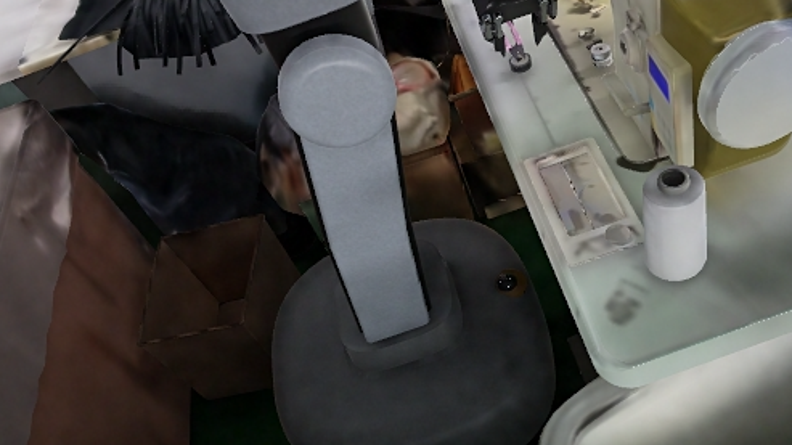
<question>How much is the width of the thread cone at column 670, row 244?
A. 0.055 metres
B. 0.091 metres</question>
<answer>A</answer>
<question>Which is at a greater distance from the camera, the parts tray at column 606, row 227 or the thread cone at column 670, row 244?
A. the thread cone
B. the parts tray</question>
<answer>B</answer>
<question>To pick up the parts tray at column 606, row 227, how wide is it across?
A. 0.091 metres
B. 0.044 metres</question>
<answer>A</answer>
